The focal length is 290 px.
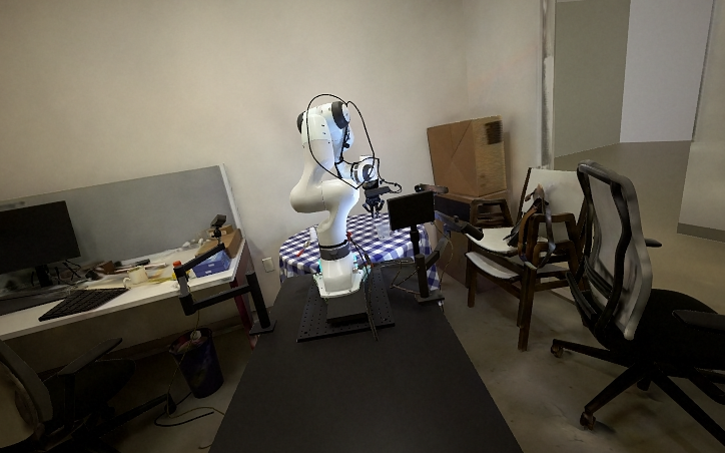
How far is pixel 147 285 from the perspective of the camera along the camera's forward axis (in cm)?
157.3

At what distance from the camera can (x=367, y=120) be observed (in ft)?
7.538

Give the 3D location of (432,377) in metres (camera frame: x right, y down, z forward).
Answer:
(0.164, 0.356, 0.690)

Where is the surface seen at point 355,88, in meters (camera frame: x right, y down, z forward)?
(-0.052, -1.059, 2.216)

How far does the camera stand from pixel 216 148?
2.046 meters

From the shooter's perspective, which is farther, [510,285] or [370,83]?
[370,83]

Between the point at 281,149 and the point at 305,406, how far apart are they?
6.102ft

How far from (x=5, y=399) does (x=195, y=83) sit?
1.809m

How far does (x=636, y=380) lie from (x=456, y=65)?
2.327 meters

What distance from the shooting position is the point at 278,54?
2.016m

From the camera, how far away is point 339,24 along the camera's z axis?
6.824 ft

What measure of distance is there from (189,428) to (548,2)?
10.222 feet

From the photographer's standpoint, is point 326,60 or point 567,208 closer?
point 567,208

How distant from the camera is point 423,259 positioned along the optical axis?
945 mm

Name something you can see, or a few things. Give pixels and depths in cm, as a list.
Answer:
- office chair (669, 339): 107.5 cm
- screen (37, 224): 166.6 cm
- desk chair (44, 409): 106.0 cm

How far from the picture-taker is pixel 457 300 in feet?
7.423

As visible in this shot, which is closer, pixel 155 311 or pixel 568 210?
pixel 568 210

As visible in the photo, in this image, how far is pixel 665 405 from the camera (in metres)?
1.275
